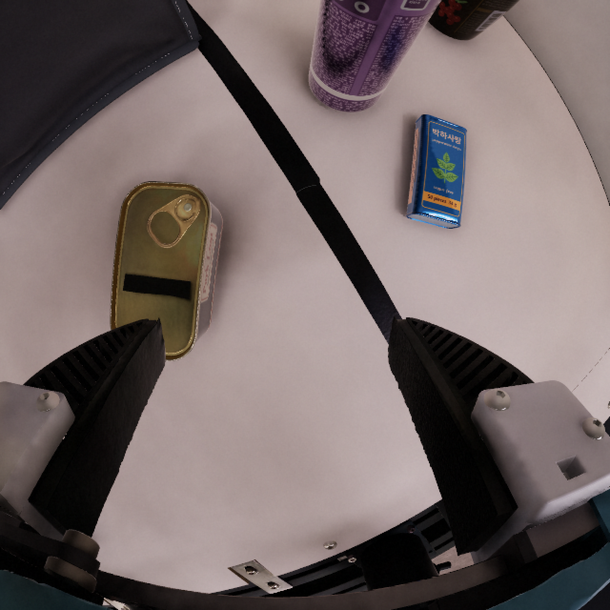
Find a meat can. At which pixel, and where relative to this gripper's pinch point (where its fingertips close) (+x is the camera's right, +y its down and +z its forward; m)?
(171, 253), offset (-0.062, -0.043, 0.034)

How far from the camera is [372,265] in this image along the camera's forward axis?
217mm

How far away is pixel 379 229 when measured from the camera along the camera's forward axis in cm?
21.4

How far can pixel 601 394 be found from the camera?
255 mm

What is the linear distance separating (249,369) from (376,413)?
0.104m

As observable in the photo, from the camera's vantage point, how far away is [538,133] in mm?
211

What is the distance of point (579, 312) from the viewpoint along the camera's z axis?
0.236 m

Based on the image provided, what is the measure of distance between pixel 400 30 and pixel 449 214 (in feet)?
0.413

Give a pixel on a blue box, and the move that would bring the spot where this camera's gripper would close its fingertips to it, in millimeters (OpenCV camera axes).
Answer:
(436,187), offset (101, -95, 64)

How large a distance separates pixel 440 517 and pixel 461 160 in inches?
13.32

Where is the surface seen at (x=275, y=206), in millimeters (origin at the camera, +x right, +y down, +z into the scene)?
(-20, -67, 207)

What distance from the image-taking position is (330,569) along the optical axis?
0.856 ft

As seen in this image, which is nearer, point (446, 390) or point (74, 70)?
point (446, 390)

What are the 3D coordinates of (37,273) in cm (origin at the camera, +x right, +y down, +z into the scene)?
(-22.8, -2.7, 19.9)

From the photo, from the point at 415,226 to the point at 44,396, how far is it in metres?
0.229

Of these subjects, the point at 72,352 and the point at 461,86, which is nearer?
the point at 72,352

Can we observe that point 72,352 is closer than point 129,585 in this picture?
No

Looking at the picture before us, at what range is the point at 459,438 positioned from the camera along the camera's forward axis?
0.064m

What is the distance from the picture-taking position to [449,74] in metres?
0.200
